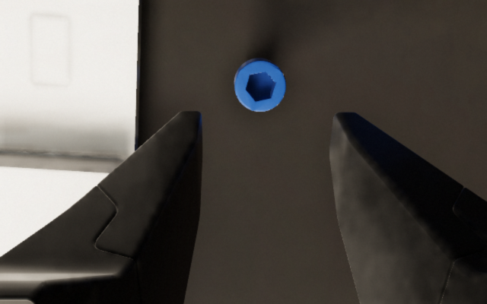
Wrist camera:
Determine whether the small blue cylinder is within 2 centimetres of the end-effector fingertips.
=> no
how much further does the gripper need to advance to be level with pixel (225, 188)
Answer in centimeters.
=> approx. 4.1 centimetres
In this wrist-cam shot, is pixel (214, 195) right of the fingers?
=> no
left or right of the gripper, pixel (441, 3)?
=> right
